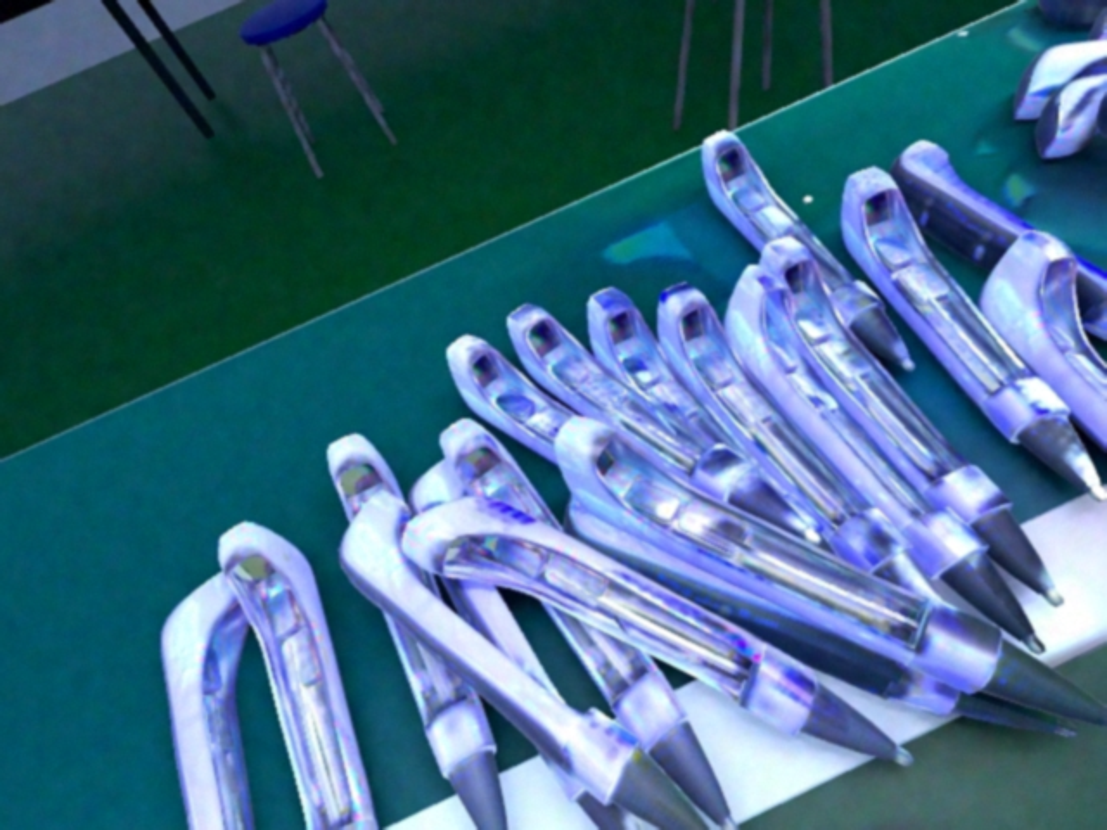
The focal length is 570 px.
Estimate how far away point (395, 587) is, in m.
0.218
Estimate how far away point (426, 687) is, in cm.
22.7
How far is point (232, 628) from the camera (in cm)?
26.9
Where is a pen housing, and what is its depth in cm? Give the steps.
Pixel: (838, 587)
Edge pixels: (810, 620), (842, 559)
Size in pixels = sqrt((842 - 810)**2 + (620 - 559)**2) = 69 px
Real size ~ 2.3 cm
Depth = focal length * real size / size in pixels = 570 * 2.3 / 69 = 19.0 cm
